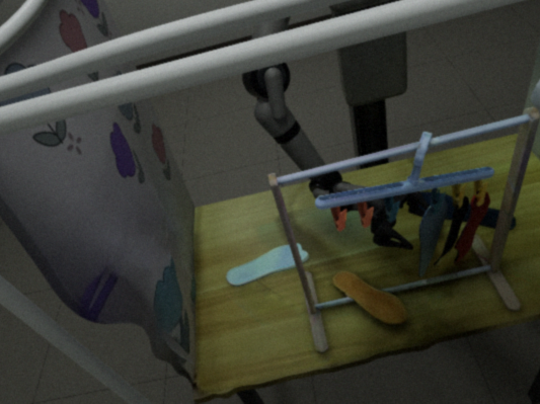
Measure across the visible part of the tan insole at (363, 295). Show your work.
True size: about 20.6 cm
Endpoints: (332, 278), (407, 318)
Size in the image = sqrt((407 - 332)^2 + (318 - 278)^2) = 85 px
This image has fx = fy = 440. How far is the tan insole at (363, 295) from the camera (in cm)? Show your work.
Distance from the camera = focal length * true size / size in the image = 440 * 20.6 / 85 = 106.6 cm
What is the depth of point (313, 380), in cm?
169.3
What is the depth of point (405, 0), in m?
0.353
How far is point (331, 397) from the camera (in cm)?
163.5
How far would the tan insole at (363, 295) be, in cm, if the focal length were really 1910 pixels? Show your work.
Distance from the camera = focal length * true size / size in the image = 1910 * 20.6 / 85 = 462.9 cm
